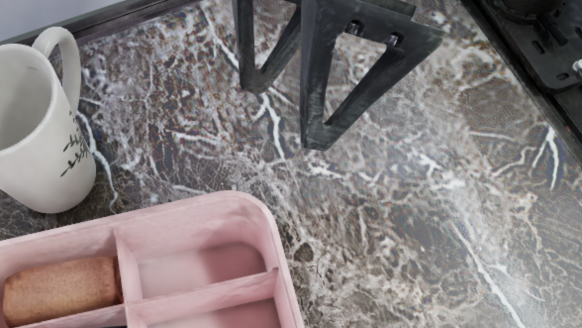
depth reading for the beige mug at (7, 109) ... 50.4 centimeters
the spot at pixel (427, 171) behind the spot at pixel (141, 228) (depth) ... 9.1 centimeters
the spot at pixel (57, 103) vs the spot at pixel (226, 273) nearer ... the spot at pixel (57, 103)
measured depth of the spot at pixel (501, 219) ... 54.2 centimeters
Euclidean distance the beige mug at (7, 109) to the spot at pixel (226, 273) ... 23.0 centimeters
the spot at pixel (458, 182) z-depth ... 55.6 centimeters
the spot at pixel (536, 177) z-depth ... 55.8 centimeters
